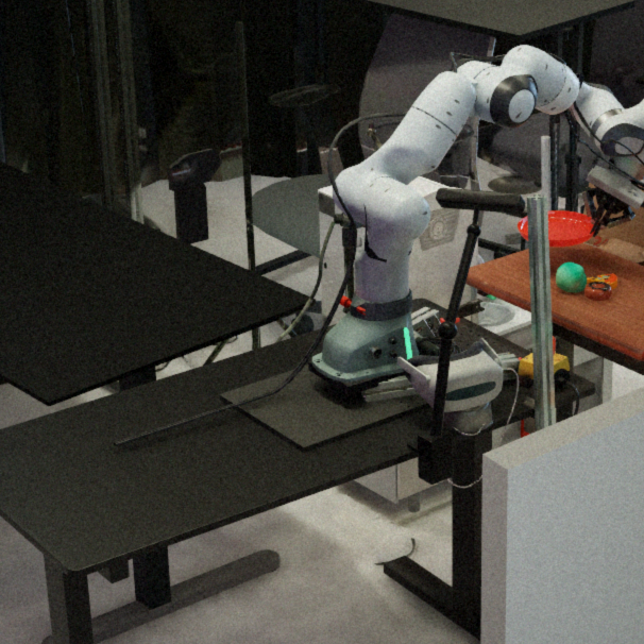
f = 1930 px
Between point (357, 226) and point (82, 569), the one that lies farther from the camera is point (357, 226).
In terms of distance to the camera, between point (146, 263) and point (490, 368) the larger belongs to point (146, 263).
In this image, the depth of point (556, 99) is roughly 3.98 m.
The distance from the camera to the green ball at (577, 283) is 4.29 m.
The camera's distance to point (547, 94) comes out to 3.96 m.
The distance between the lens and point (359, 264) is 3.88 m.
